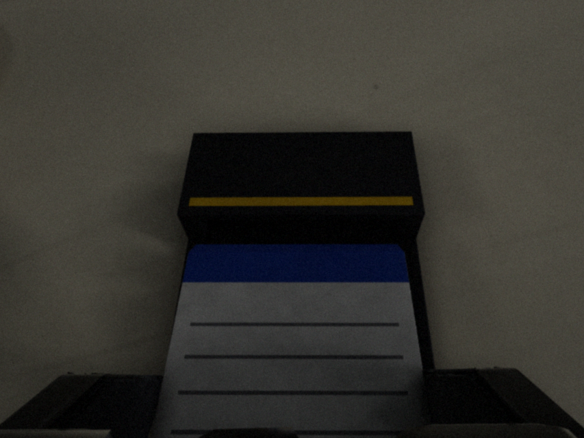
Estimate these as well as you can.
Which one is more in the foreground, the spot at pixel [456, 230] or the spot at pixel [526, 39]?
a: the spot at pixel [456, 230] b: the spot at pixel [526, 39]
a
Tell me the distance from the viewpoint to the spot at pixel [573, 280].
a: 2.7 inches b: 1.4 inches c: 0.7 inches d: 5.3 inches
d
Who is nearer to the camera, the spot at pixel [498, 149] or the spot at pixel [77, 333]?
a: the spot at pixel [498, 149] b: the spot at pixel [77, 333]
b
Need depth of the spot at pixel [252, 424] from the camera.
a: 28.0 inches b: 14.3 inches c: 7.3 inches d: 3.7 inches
d
